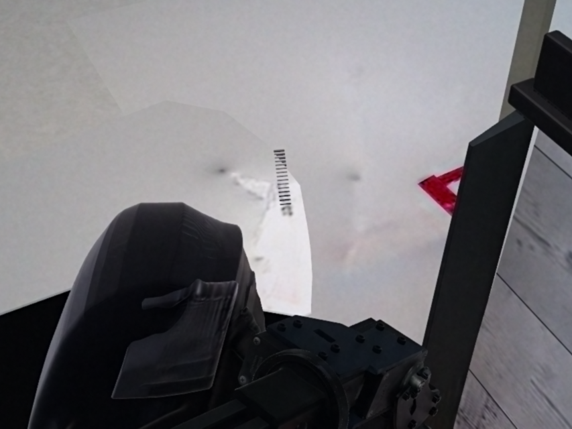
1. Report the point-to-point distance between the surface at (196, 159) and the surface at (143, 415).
40.3 centimeters
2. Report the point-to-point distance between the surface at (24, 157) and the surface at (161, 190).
18.8 centimeters
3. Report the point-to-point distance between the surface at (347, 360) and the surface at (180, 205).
52.0 centimeters
